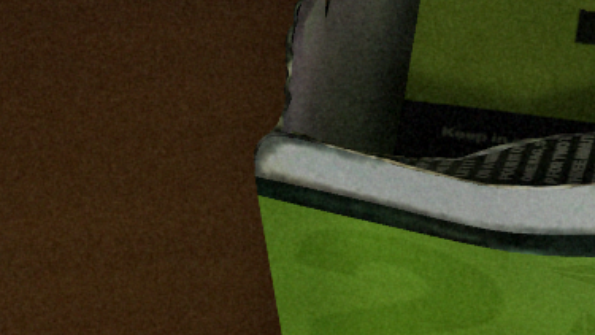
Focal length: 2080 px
need distance the surface at (448, 51) to the surface at (15, 307)
Roughly is fine.
About 9 cm
please estimate depth for the surface at (218, 18)
Roughly is fine.
About 44 cm
In three-dimensional space, how far apart are the surface at (359, 48) and the surface at (218, 18)? Roughly is fine.
About 8 cm
